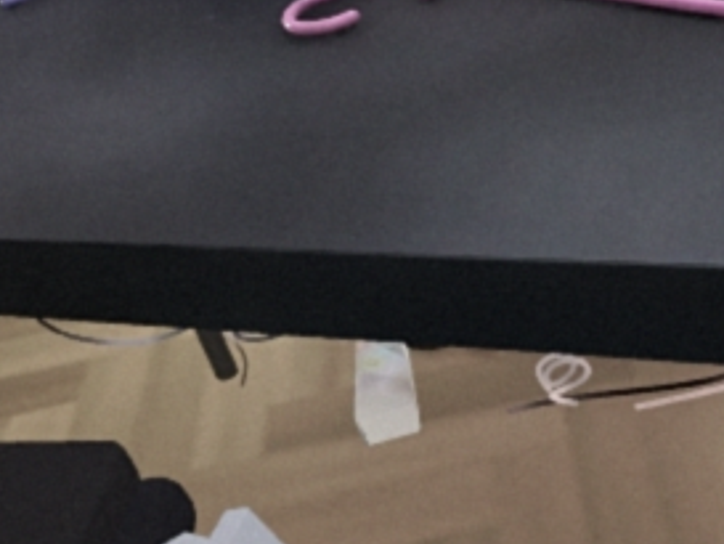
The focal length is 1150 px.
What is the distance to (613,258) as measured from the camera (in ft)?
1.317

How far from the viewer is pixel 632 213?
0.420 metres

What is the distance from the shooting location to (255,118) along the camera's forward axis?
1.862 ft

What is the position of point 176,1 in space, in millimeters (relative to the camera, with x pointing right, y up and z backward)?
(-111, 164, -725)

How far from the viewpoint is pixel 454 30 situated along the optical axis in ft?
1.928

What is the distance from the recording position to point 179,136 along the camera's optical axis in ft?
1.882

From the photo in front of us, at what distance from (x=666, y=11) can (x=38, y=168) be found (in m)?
0.314

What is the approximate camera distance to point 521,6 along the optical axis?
0.590 m

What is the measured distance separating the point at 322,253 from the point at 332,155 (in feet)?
0.244

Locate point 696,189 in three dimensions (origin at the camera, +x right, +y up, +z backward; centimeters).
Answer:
(12.5, 3.1, -42.1)

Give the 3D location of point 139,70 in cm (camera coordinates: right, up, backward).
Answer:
(-12.0, 11.0, -65.3)

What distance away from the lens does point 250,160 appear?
0.534 m

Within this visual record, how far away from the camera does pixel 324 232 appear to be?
0.468 meters

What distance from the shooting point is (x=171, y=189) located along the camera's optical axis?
532 mm
